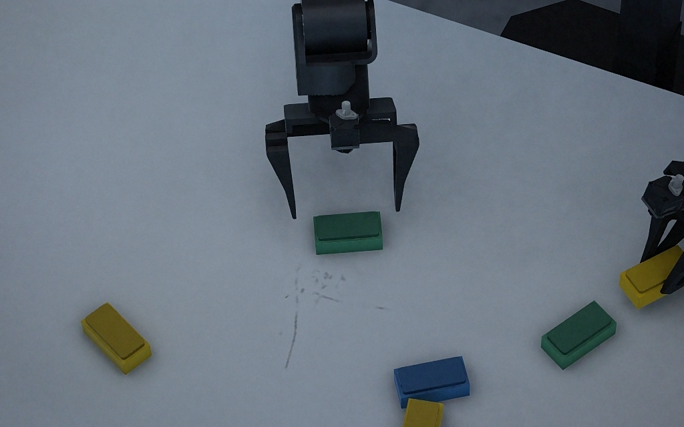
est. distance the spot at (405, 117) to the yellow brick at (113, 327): 1.2 feet
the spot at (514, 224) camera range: 7.2 feet
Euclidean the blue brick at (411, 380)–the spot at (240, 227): 0.8 feet
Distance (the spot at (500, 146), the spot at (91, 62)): 1.4 feet
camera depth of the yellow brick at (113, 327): 6.9 feet
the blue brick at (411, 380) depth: 6.8 feet
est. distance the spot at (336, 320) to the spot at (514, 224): 0.7 feet
